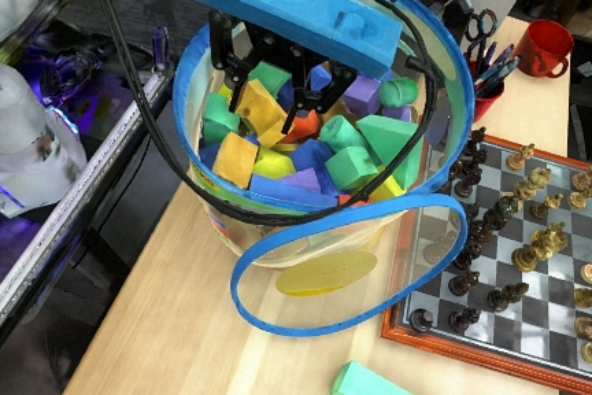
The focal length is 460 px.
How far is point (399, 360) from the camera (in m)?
0.60
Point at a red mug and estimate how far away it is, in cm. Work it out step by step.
Pixel: (541, 40)
Edge pixels: (534, 76), (552, 22)
Span in the image = √((552 - 534)² + (76 - 22)²) = 57 px
Actual span ≈ 11.1 cm
Distance = focal length · actual span / span in the image = 460 · 11.1 / 57 = 89.6 cm
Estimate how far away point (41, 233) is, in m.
0.70
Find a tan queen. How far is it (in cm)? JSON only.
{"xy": [525, 257], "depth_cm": 66.1}
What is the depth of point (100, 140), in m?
0.82
